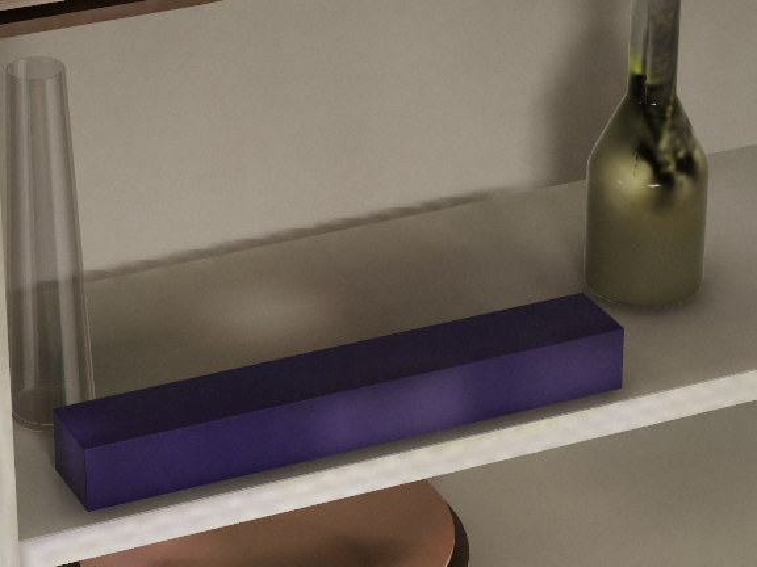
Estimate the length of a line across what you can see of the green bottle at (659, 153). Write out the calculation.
True size ≈ 6.0 cm
Opposite edges: (591, 151), (706, 155)
Size in the image = √((706 - 591)² + (155 - 151)²) = 115 px
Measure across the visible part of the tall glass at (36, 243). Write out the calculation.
True size ≈ 3.7 cm
Opposite edges: (5, 245), (81, 241)
Size in the image = √((81 - 5)² + (245 - 241)²) = 76 px
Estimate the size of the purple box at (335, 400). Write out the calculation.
True size ≈ 29.5 cm
Opposite edges: (55, 463), (624, 337)
Size in the image = √((624 - 55)² + (463 - 337)²) = 583 px
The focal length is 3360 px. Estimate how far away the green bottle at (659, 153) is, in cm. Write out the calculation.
Distance from the camera = focal length · true size / size in the image = 3360 · 6.0 / 115 = 175.3 cm
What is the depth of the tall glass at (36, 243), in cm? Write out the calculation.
Distance from the camera = focal length · true size / size in the image = 3360 · 3.7 / 76 = 163.6 cm
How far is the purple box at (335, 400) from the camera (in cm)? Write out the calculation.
Distance from the camera = focal length · true size / size in the image = 3360 · 29.5 / 583 = 170.0 cm
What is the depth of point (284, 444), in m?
1.62
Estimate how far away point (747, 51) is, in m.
1.92
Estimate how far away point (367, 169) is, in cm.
184.9
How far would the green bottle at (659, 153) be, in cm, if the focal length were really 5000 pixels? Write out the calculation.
Distance from the camera = focal length · true size / size in the image = 5000 · 6.0 / 115 = 260.9 cm
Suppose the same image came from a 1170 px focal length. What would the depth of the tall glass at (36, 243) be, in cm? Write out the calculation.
Distance from the camera = focal length · true size / size in the image = 1170 · 3.7 / 76 = 57.0 cm
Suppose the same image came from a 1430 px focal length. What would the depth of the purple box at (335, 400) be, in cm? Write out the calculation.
Distance from the camera = focal length · true size / size in the image = 1430 · 29.5 / 583 = 72.4 cm
